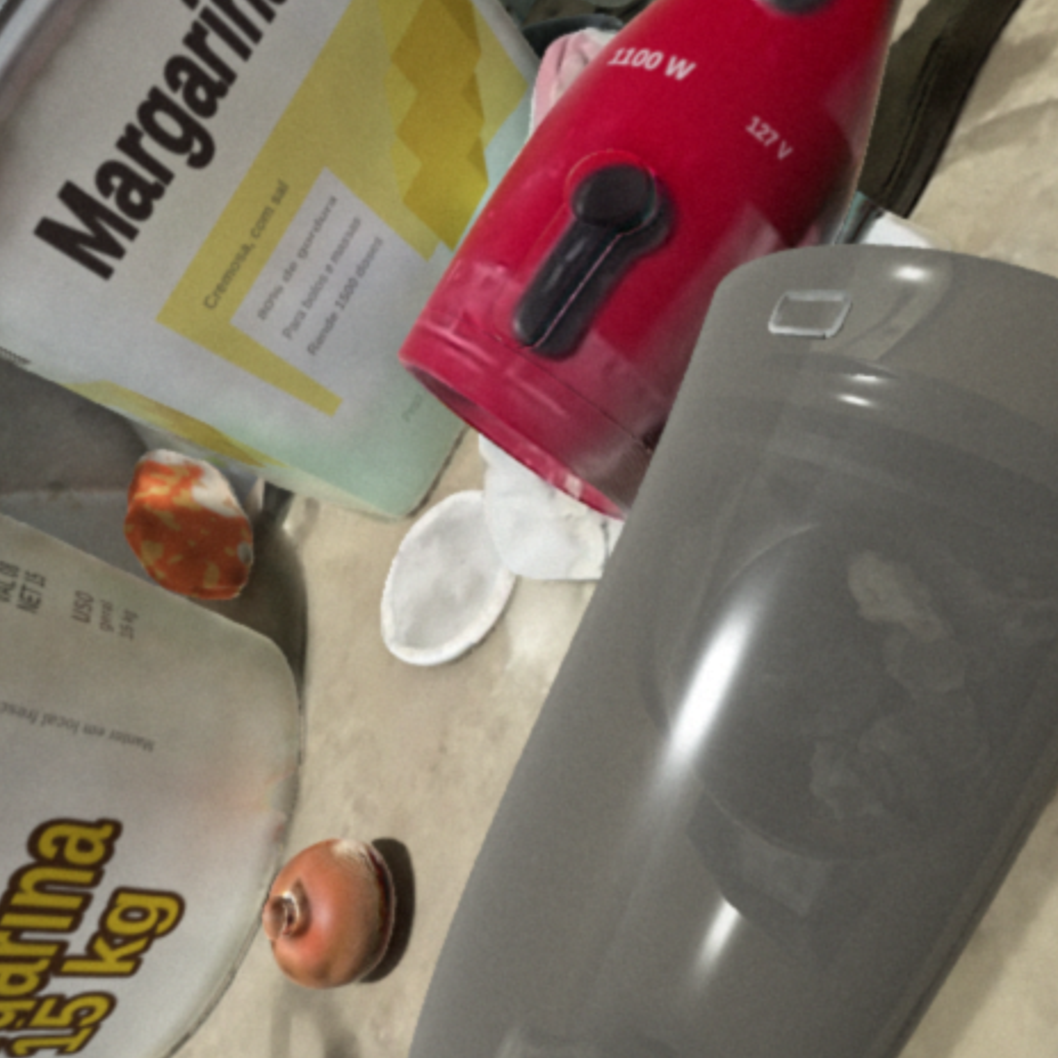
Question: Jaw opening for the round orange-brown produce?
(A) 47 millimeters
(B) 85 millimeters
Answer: A

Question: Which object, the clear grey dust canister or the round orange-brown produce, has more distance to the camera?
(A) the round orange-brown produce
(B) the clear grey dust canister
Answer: A

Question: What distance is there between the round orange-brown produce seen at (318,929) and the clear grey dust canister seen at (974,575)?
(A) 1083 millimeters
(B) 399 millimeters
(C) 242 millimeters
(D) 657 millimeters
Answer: C

